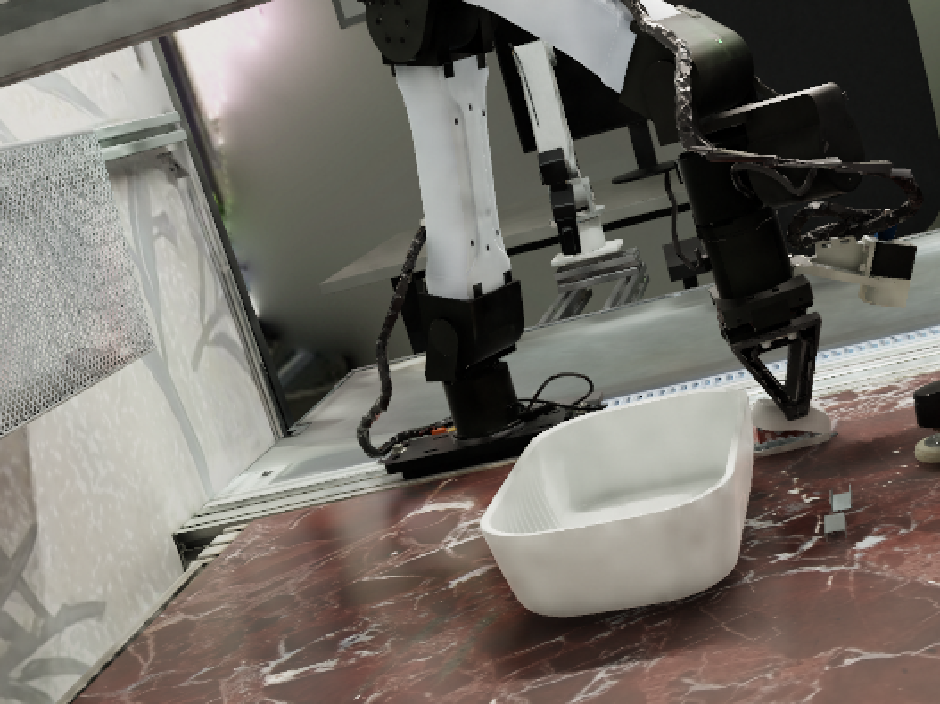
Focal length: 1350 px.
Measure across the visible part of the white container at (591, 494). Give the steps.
True size ≈ 17.7 cm
Edges: (483, 534), (750, 481)
Apparent size = √((750 − 483)² + (534 − 481)²) = 272 px
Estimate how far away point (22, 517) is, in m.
1.068
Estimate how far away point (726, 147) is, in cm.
93.9
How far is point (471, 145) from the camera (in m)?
1.111
